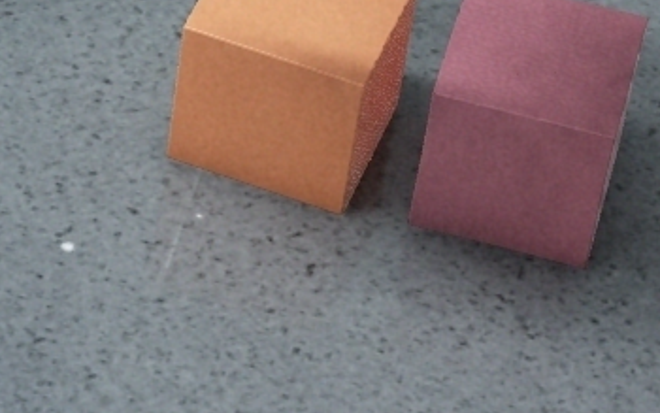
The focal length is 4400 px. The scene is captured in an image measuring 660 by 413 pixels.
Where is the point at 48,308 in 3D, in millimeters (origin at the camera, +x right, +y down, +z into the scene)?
(-90, 32, 1404)

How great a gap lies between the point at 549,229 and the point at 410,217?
0.047m

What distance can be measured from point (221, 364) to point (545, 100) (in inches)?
5.28

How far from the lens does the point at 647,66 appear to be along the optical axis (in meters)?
1.518

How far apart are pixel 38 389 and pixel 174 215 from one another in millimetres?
91

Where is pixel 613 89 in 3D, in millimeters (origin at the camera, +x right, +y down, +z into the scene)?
(92, -38, 1418)

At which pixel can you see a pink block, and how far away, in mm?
[562, 129], 1404 mm

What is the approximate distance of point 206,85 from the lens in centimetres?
143.0

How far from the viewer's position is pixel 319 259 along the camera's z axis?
4.705 ft

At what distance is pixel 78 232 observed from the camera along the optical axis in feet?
4.689

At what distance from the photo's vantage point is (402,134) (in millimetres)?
1480

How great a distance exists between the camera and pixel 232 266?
1427 millimetres

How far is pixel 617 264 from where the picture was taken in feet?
4.753

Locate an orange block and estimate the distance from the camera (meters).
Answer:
[302,78], 1.413 meters

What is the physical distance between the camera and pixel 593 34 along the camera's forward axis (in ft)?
4.708

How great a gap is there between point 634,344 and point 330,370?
10.2 cm
